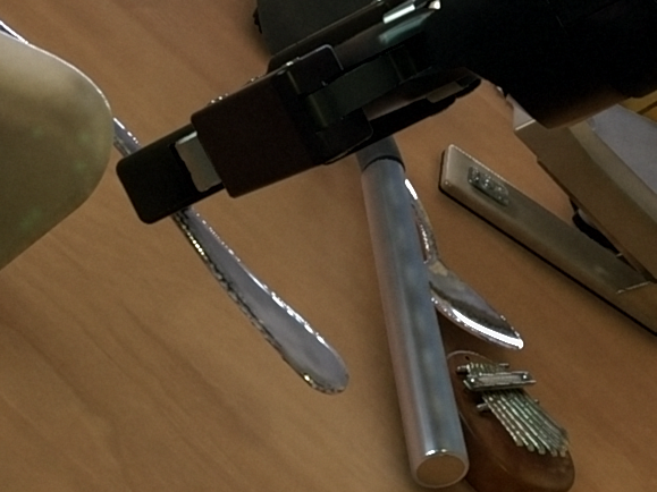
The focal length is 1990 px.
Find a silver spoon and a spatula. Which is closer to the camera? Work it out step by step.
Silver spoon: pixel (460, 312), depth: about 81.9 cm
Spatula: pixel (432, 455), depth: about 70.9 cm
Comparison: 70.9 < 81.9
Closer to the camera: spatula
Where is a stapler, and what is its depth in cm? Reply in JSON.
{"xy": [487, 198], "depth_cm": 89.9}
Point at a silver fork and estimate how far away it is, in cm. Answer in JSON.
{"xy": [291, 348], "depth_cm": 59.9}
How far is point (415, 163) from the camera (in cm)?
89.7
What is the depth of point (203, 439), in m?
0.666
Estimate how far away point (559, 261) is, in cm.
90.2
